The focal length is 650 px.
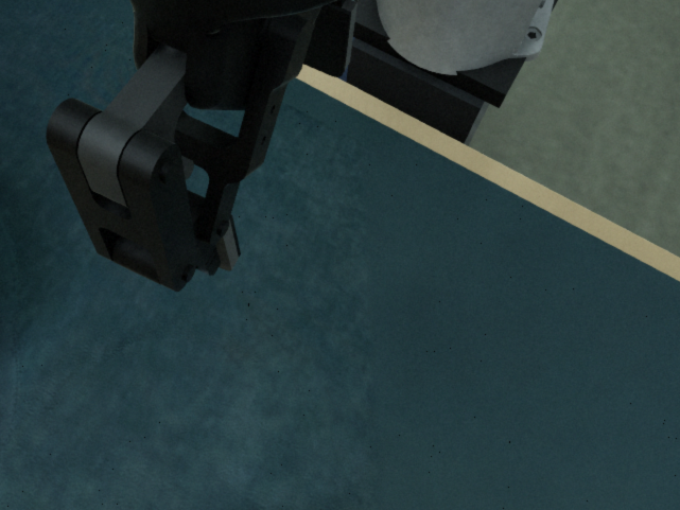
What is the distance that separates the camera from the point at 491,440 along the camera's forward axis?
514mm

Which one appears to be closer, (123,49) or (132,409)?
(132,409)

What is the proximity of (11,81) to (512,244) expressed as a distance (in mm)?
480

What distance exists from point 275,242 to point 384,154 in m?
0.13

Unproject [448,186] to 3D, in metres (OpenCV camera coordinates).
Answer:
(0.097, -0.062, 0.587)

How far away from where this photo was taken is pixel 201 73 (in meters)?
0.14

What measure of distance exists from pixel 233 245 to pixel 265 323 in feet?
1.07

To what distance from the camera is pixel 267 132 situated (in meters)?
0.17

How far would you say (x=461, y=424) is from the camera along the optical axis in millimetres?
517

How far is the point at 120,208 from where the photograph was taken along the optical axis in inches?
5.87

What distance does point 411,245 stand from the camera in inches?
22.28

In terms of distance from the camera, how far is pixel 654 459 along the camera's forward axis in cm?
51.6

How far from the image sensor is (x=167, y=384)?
0.51 meters

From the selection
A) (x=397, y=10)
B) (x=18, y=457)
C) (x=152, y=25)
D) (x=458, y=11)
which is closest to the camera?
(x=152, y=25)

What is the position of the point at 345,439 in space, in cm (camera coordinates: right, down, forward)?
(0.4, 14.5, 50.8)

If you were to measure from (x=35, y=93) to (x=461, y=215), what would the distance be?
40.4 cm

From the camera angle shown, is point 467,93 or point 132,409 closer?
point 132,409

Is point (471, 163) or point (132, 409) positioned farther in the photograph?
point (471, 163)

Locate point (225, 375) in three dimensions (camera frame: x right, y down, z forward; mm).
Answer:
(-92, 97, 519)

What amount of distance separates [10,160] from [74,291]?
0.456 ft

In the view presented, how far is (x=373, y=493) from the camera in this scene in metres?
0.49

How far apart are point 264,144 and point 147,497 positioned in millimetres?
395

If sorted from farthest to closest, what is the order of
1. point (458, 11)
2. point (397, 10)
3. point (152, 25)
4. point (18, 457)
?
point (397, 10) → point (458, 11) → point (18, 457) → point (152, 25)
